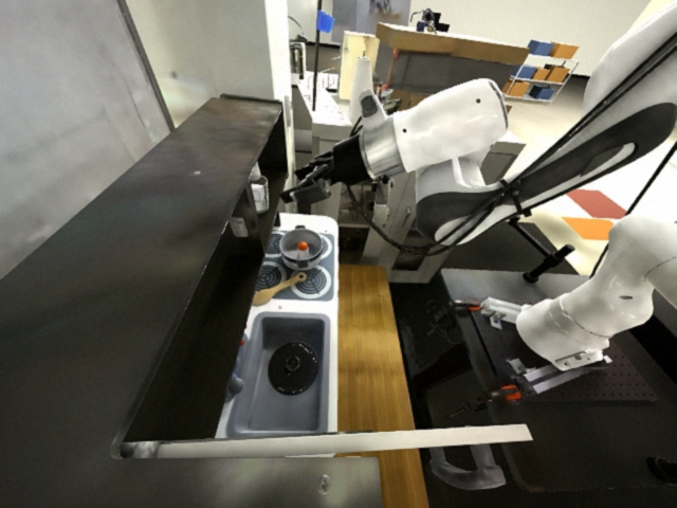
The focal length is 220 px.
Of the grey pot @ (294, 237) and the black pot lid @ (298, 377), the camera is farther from the grey pot.
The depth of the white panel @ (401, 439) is 148 millimeters.
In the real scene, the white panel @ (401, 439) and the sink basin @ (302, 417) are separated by 435 millimeters, point to point.
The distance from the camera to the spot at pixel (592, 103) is 241 millimeters.
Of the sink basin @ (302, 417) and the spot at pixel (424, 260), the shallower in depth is the sink basin @ (302, 417).
